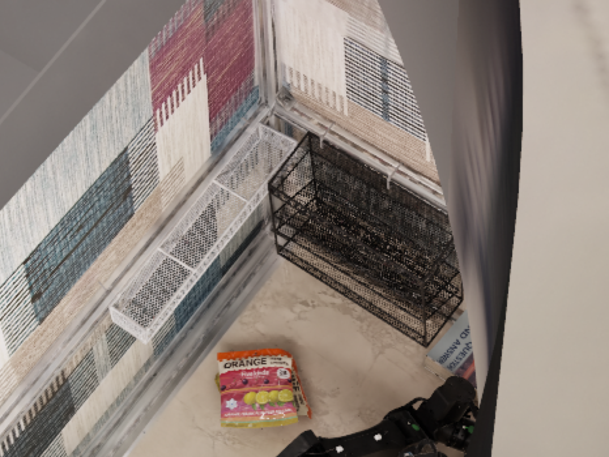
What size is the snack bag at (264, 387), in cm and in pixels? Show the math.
Actual size ≈ 12.6 cm
Endpoints: (221, 391), (292, 385)
Size in pixels = √((292 − 221)² + (391 − 385)²) = 71 px
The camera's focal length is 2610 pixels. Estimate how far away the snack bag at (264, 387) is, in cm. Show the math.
Distance from the camera = focal length × actual size / size in pixels = 2610 × 12.6 / 71 = 463.2 cm
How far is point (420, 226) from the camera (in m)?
4.471
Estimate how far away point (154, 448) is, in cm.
460.2
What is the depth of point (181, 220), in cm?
437.3
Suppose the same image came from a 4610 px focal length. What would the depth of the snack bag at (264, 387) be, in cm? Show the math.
Distance from the camera = focal length × actual size / size in pixels = 4610 × 12.6 / 71 = 818.1 cm
